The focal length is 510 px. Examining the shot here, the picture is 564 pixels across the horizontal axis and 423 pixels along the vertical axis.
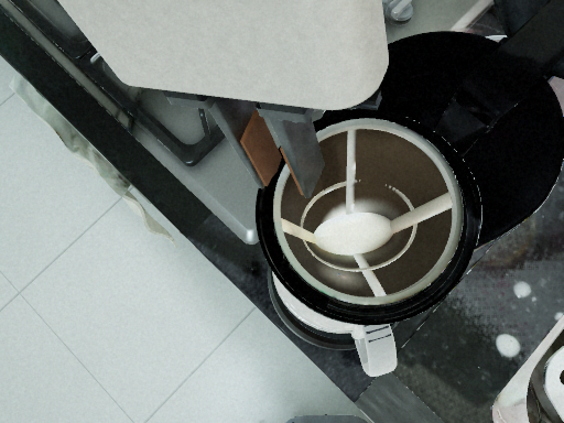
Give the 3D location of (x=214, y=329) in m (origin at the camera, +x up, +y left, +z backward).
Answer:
(-0.355, 0.203, -1.532)

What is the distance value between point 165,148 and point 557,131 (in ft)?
1.577

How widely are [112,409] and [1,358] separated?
1.235 ft

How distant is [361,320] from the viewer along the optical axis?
34.3 centimetres

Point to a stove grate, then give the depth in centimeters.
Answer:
(61,39), 72.4 centimeters

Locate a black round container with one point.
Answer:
[355,311]

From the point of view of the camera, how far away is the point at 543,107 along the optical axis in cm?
38.2

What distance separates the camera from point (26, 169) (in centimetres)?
169.3

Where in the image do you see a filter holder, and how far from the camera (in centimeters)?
(378, 205), 41.9 centimeters

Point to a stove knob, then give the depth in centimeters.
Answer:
(404,9), 72.0 centimeters

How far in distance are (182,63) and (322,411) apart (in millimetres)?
1393

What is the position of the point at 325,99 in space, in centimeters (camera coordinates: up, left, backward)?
(4.7, -1.8, -21.4)

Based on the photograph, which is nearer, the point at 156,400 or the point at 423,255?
the point at 423,255

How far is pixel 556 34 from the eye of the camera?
0.337 meters

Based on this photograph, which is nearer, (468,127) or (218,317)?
(468,127)

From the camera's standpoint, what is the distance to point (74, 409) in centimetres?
148.3

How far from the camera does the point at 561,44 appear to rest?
0.338 m

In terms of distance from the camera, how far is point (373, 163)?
38.3 cm

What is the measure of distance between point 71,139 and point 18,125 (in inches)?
44.54

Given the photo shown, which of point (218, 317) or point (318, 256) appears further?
point (218, 317)

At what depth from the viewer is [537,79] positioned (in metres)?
0.361
